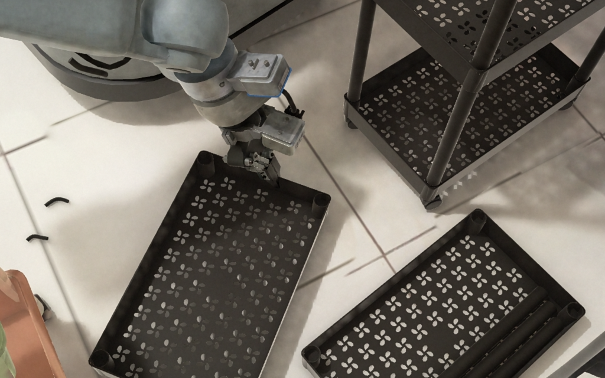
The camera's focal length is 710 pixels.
Input: Point x=225, y=317 vs point x=516, y=99: is the first one farther from the camera? Answer yes or no.
Output: No
Input: Who's closer to the camera, the black tray at pixel x=314, y=199 or point x=464, y=69?
Output: Point x=464, y=69
Input: Next, the distance between the black tray at pixel x=314, y=199 and the black pole at pixel x=502, y=18. Give it in cm.
Output: Approximately 37.8 centimeters
Input: I'm wondering how far point x=44, y=372 is from point x=516, y=99. Give it in cm.
Output: Approximately 75.3 centimeters
Input: From where this photo was taken, how far away is the black pole at pixel x=502, y=18? Give it in cm.
Output: Approximately 66.5 centimeters
Input: how far away is point x=433, y=94 from the camera in this shot
Give it in cm.
Output: Approximately 106.8 centimeters
